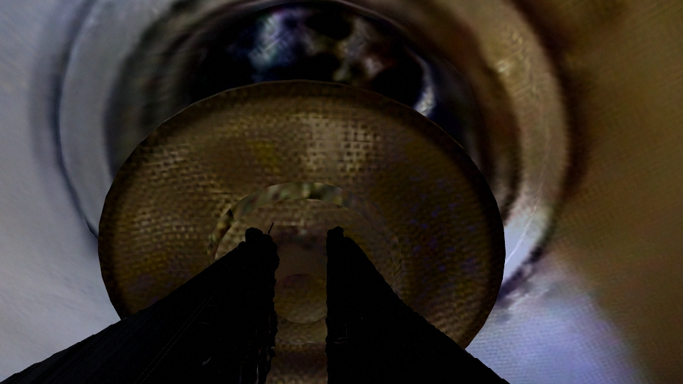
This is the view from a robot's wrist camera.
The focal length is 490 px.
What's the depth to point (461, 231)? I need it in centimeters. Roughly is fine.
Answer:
10 centimeters
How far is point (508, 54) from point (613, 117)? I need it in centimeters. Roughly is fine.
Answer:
3 centimeters
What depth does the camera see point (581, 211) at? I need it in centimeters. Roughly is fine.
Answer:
12 centimeters
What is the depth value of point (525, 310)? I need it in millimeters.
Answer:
133 millimeters
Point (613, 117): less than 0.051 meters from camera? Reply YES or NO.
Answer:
NO
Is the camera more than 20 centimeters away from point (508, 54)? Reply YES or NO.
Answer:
NO
